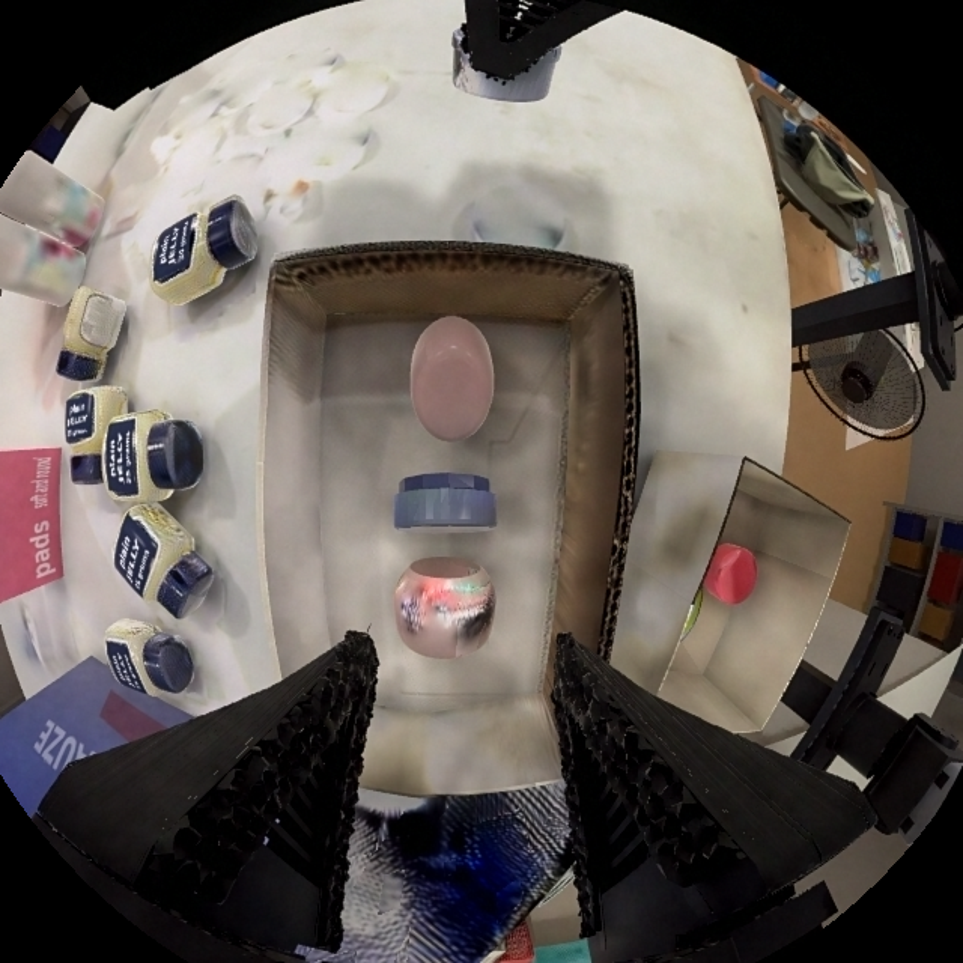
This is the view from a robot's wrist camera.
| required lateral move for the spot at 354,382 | left |
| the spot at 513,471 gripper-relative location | 19 millimetres right; 23 millimetres up; 82 millimetres forward |
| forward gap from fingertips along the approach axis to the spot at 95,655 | 40 millimetres |
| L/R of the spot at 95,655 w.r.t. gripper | left |
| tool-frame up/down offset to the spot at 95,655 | 95 millimetres down |
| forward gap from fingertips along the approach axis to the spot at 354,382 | 86 millimetres |
